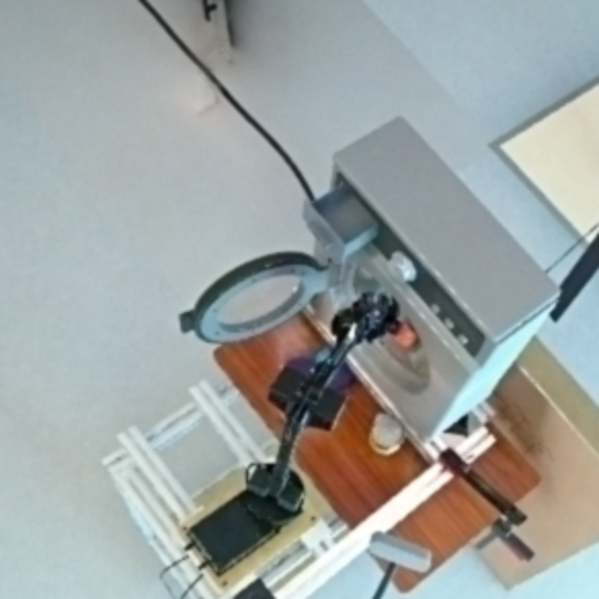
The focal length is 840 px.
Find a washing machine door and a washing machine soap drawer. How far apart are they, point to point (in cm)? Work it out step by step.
Washing machine door: at (277, 292), depth: about 146.9 cm
Washing machine soap drawer: at (323, 218), depth: about 131.8 cm
Gap in the image plane: about 13.0 cm
Depth gap = 146.9 - 131.8 = 15.1 cm
Straight-line distance = sqrt(gap in the image plane^2 + depth gap^2) = sqrt(13.0^2 + 15.1^2) = 19.9 cm
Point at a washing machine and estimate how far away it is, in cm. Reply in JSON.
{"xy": [437, 222], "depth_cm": 126.4}
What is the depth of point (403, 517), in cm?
160.2
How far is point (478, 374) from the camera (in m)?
1.322
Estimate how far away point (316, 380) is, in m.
1.203
